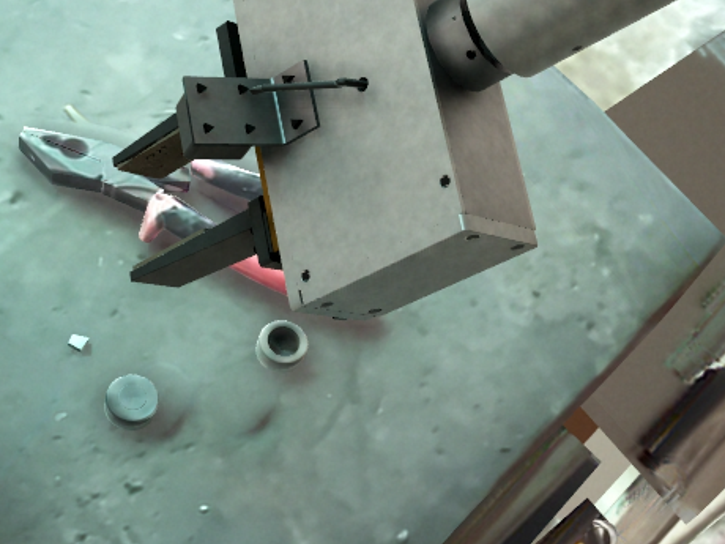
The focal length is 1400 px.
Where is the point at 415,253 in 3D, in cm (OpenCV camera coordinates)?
(1.8, -0.6, 47.2)

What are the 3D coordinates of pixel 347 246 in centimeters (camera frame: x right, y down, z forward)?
(-0.5, -0.9, 49.3)

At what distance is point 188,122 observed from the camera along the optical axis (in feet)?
1.677

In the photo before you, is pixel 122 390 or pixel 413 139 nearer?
pixel 413 139

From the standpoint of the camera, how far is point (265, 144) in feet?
1.684

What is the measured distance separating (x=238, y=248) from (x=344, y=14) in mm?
108

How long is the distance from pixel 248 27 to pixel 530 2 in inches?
5.11

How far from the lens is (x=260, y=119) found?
0.516 metres

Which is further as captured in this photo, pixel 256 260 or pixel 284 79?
pixel 256 260

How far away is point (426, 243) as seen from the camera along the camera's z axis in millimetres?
469

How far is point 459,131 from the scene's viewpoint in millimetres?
477

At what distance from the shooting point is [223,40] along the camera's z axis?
21.75 inches

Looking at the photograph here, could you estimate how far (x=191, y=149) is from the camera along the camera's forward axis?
51.1 cm

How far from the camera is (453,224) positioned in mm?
463

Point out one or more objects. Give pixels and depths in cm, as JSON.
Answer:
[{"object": "round cap", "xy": [137, 398], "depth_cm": 61.6}]

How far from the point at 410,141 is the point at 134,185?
0.750ft

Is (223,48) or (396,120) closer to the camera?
(396,120)

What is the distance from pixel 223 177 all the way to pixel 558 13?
26.8cm
